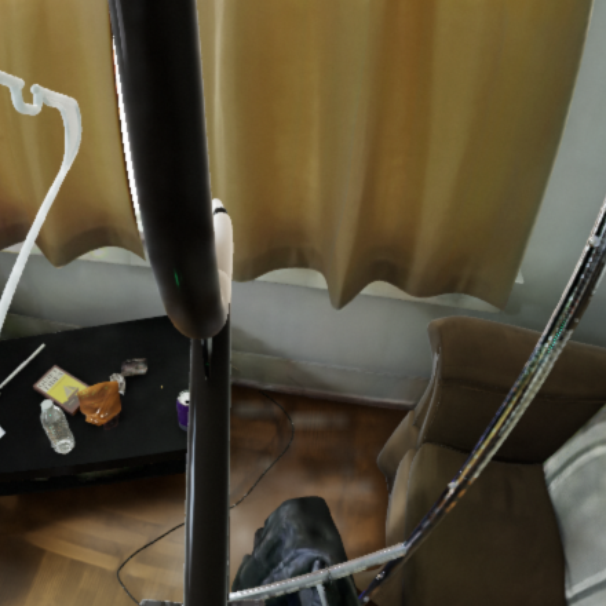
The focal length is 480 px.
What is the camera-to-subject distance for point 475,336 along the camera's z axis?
1273mm

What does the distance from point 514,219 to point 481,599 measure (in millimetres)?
968

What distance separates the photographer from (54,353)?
1414 mm

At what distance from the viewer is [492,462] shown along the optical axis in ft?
4.281

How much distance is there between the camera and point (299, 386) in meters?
1.954

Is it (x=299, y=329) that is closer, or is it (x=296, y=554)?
(x=296, y=554)

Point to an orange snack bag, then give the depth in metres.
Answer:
[94, 401], 1.197 metres

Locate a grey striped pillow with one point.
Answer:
(605, 557)

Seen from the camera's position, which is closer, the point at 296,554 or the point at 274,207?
the point at 296,554

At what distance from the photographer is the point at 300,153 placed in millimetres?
1182

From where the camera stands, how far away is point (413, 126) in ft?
3.598

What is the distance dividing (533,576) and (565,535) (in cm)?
15.8

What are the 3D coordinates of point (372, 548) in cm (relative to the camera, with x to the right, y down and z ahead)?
(26.4, 84.3, 149.5)

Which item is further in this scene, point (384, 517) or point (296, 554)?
point (384, 517)

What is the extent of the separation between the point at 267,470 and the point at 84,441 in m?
0.731

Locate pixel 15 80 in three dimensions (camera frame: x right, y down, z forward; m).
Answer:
(-0.149, -0.122, 0.203)

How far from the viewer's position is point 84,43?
38.84 inches

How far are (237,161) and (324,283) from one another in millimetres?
554

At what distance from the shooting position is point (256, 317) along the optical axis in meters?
1.753
